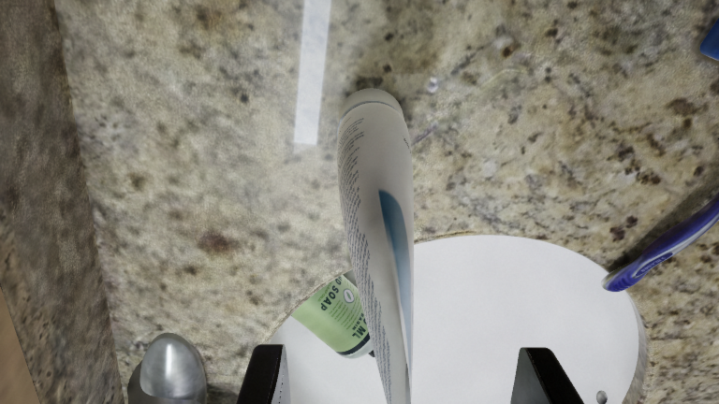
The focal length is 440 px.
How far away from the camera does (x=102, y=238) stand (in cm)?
29.4

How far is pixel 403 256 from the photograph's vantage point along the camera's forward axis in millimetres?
109

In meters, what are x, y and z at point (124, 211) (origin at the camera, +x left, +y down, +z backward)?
(0.151, 0.006, -0.284)

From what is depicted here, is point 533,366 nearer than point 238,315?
Yes

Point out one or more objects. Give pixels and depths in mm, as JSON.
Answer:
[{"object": "dark blue razor", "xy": [687, 229], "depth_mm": 270}]

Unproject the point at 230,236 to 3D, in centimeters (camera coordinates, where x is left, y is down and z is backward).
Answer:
(8.5, 2.3, -29.4)

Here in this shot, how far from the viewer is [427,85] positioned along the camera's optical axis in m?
0.242

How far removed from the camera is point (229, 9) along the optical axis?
0.725 ft

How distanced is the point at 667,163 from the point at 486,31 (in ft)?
0.467

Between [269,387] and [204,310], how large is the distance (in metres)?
0.263

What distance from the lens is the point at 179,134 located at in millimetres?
256

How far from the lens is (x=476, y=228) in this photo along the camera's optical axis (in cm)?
29.2

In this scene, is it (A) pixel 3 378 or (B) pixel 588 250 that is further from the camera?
(B) pixel 588 250

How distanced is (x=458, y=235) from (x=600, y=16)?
14.7cm

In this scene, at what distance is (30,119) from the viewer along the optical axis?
21.3 centimetres

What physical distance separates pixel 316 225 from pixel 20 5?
185 millimetres

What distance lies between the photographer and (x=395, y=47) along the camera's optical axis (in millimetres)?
231

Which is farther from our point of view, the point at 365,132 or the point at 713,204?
the point at 713,204
